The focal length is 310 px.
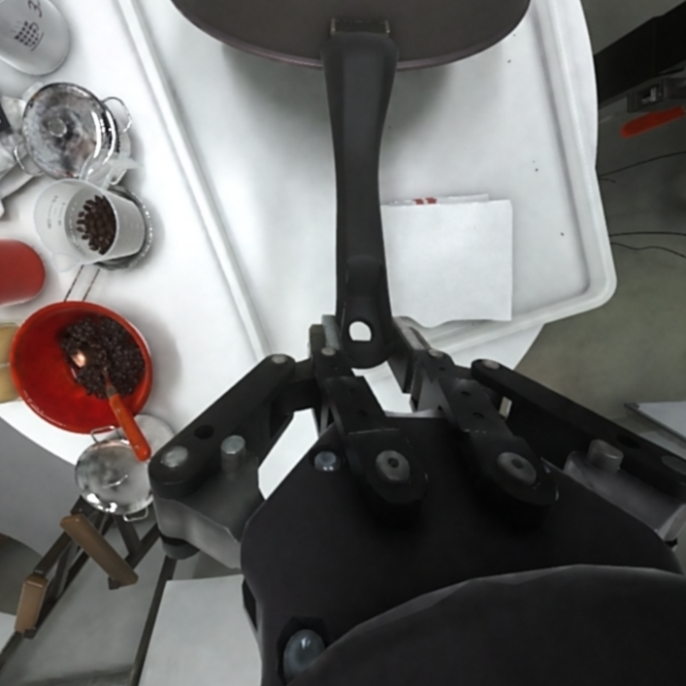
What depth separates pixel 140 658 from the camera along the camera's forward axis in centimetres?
71.8

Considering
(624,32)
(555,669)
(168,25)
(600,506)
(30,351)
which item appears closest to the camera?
(555,669)

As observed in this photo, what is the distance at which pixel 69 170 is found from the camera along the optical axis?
26.8 centimetres

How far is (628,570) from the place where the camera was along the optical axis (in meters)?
0.042

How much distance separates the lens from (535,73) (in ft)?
1.142

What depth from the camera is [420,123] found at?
0.347m

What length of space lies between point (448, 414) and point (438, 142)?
1.256 feet

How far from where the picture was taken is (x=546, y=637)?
0.112 ft

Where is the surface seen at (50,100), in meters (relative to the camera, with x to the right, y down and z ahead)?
(-0.300, -0.249, 0.242)

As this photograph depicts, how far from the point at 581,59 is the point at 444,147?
7.25 inches

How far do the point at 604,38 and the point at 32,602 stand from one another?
6.979 feet

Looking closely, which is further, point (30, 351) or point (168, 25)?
point (30, 351)

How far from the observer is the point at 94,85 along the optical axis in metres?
0.282

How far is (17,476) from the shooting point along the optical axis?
0.793 m

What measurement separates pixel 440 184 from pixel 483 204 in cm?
5.6

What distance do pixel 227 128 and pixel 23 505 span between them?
1.147 m

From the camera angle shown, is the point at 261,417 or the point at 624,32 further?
the point at 624,32

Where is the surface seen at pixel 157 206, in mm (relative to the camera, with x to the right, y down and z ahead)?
(-235, -175, 335)

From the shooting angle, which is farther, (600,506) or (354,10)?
(354,10)

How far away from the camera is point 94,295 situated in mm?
358

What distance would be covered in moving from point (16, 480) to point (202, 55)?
1124 mm

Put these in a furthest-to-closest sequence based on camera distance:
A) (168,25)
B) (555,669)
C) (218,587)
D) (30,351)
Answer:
(218,587) → (30,351) → (168,25) → (555,669)

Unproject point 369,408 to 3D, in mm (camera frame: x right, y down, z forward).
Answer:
(5, 15, 88)
